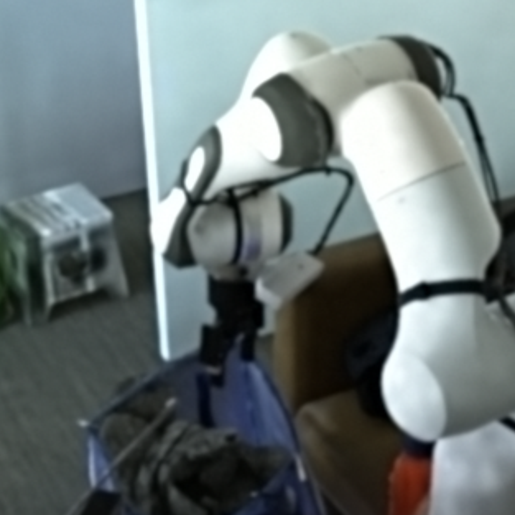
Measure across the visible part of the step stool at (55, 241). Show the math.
Actual size ≈ 26.3 cm
Opposite edges: (42, 194), (71, 296)
Size in the image = √((71 − 42)² + (296 − 194)²) = 106 px
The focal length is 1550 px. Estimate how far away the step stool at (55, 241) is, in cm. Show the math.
Distance = focal length × actual size ÷ size in the image = 1550 × 26.3 ÷ 106 = 384.6 cm
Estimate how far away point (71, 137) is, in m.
4.070
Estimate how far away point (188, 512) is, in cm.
225.6
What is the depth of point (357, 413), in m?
2.609
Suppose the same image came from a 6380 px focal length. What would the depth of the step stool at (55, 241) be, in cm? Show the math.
Distance = focal length × actual size ÷ size in the image = 6380 × 26.3 ÷ 106 = 1583.0 cm
